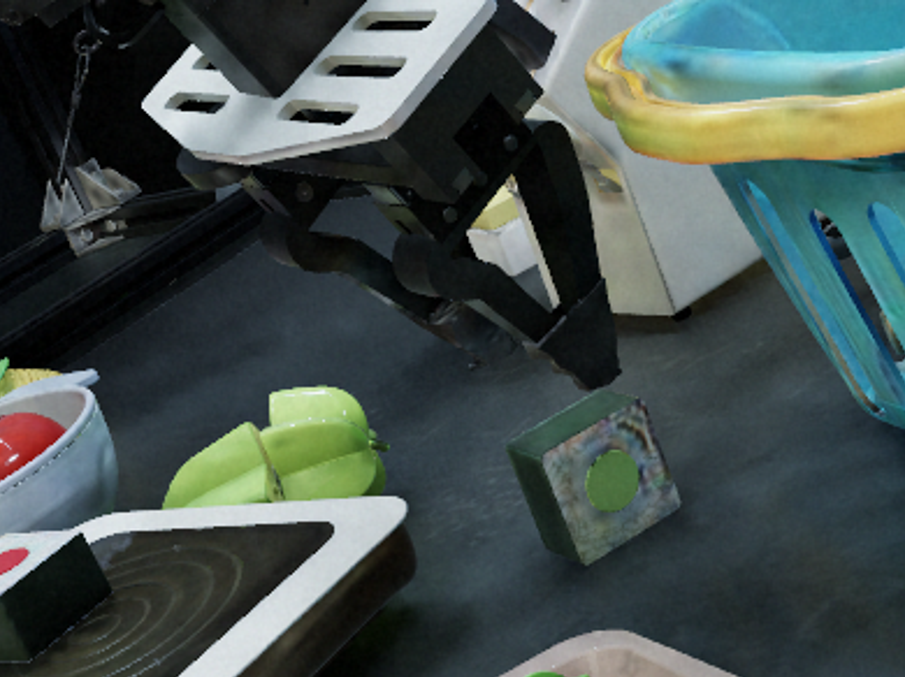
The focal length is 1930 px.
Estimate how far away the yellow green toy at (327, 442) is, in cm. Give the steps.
Actual span ≈ 3.8 cm
Endpoints: (265, 446), (375, 439)
Span in pixels = √((375 - 265)² + (446 - 439)²) = 110 px
Distance from the camera = focal length × actual span / span in pixels = 1930 × 3.8 / 110 = 66.7 cm
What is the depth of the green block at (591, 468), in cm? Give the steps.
Actual span ≈ 4.2 cm
Endpoints: (567, 408), (621, 542)
Span in pixels = √((621 - 567)² + (542 - 408)²) = 144 px
Distance from the camera = focal length × actual span / span in pixels = 1930 × 4.2 / 144 = 56.3 cm
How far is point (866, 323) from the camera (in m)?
0.523
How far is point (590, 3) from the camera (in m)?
0.666
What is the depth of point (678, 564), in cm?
54.2
